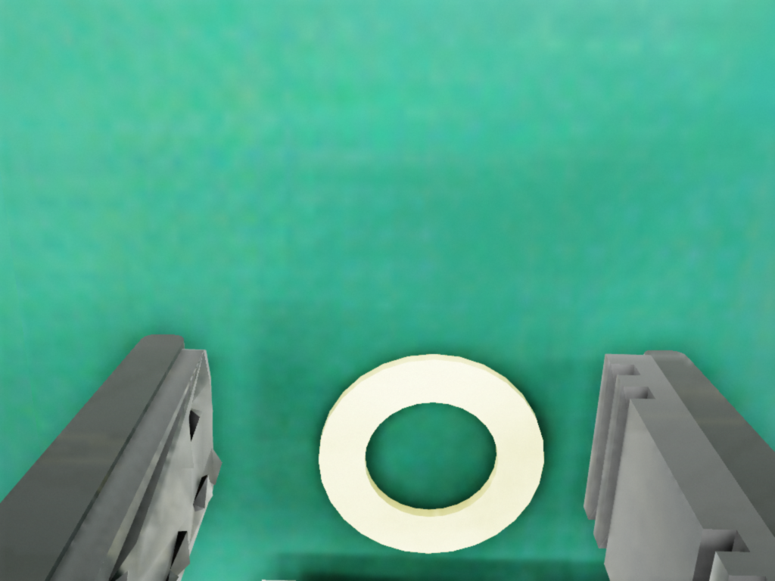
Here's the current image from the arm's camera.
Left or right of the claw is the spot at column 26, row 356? left
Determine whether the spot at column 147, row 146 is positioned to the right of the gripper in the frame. no
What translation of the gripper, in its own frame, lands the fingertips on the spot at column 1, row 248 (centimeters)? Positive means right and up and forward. -4.0, 1.4, 1.0
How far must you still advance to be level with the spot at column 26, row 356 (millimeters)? 9
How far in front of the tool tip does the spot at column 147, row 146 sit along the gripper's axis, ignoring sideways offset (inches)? 0.4
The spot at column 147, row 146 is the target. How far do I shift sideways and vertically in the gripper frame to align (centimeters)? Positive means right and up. -2.4, 2.4
